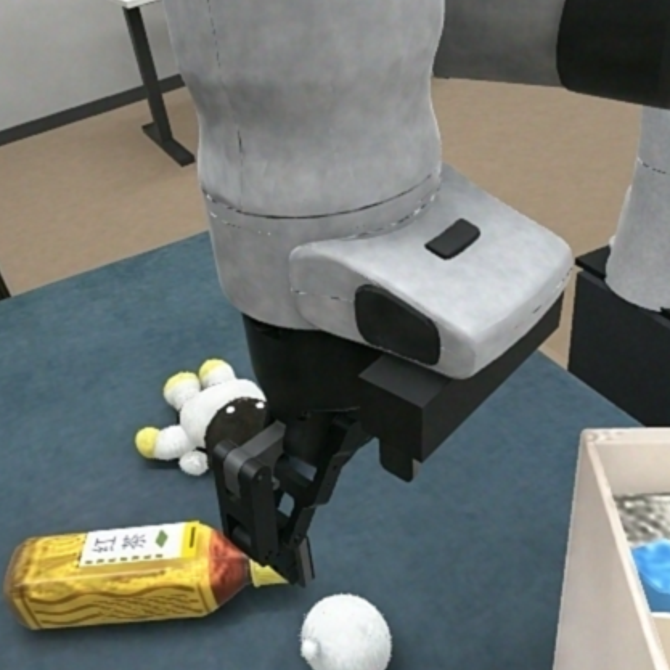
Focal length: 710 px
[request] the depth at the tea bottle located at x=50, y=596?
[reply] Looking through the camera, the tea bottle located at x=50, y=596 is about 52 cm away.
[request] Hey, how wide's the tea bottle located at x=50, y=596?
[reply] A grasp on the tea bottle located at x=50, y=596 requires a jaw opening of about 7 cm.
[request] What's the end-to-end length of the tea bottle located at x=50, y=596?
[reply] The estimated length of the tea bottle located at x=50, y=596 is 19 cm.
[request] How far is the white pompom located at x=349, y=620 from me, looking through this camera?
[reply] The z-distance from the camera to the white pompom located at x=349, y=620 is 46 cm.
